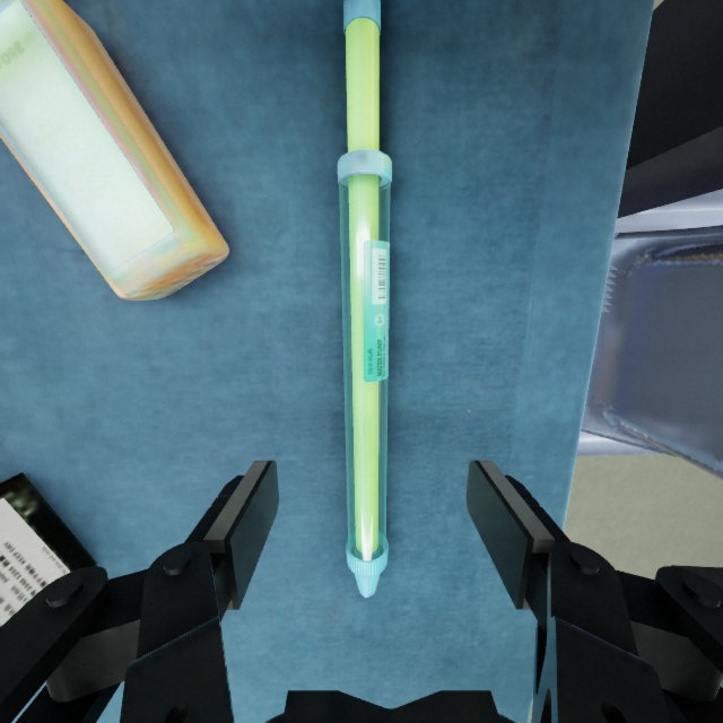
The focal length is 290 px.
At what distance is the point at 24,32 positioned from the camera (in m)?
0.12

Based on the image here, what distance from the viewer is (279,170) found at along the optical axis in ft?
0.56

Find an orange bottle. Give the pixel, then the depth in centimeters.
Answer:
[103, 180], 13.6 centimeters

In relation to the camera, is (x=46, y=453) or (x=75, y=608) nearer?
(x=75, y=608)

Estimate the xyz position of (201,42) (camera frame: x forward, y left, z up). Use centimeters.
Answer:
(15.7, 8.7, 17.5)

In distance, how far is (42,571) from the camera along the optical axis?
8.22 inches

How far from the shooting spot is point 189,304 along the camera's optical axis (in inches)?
7.53

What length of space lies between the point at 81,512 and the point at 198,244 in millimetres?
244

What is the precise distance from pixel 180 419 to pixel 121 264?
0.371 feet

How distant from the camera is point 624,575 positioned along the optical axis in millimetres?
65

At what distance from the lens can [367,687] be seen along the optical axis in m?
0.28

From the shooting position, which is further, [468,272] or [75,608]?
[468,272]

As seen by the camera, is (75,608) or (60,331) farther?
(60,331)

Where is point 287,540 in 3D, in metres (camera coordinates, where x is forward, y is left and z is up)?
(0.236, 0.061, -0.147)

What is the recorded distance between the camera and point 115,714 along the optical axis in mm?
289

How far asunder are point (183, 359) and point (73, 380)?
82 mm

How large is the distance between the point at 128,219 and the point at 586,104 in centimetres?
25.5

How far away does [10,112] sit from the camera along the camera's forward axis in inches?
5.13
